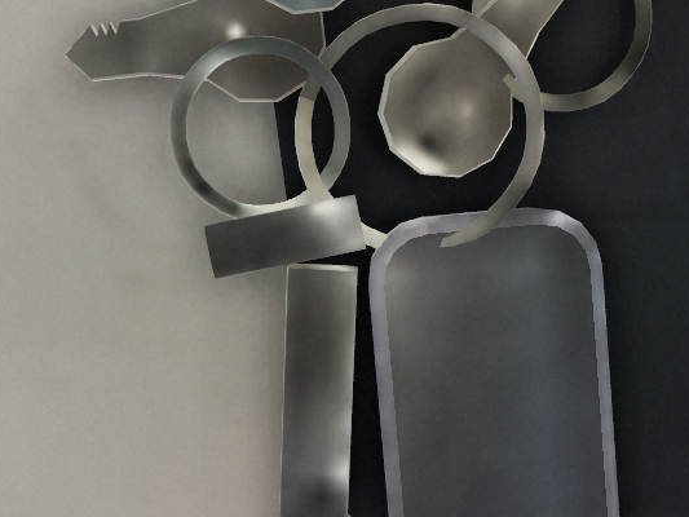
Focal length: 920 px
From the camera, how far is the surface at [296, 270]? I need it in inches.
Looks like 4.6 in.

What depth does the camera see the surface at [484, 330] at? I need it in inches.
4.6 in or so.

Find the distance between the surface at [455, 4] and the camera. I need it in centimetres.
Estimated at 12.4 cm.

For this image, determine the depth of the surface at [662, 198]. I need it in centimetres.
12.5 cm, roughly.

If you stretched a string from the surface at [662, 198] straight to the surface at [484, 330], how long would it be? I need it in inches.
Best guess: 1.3 in.

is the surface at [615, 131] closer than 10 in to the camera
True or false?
true

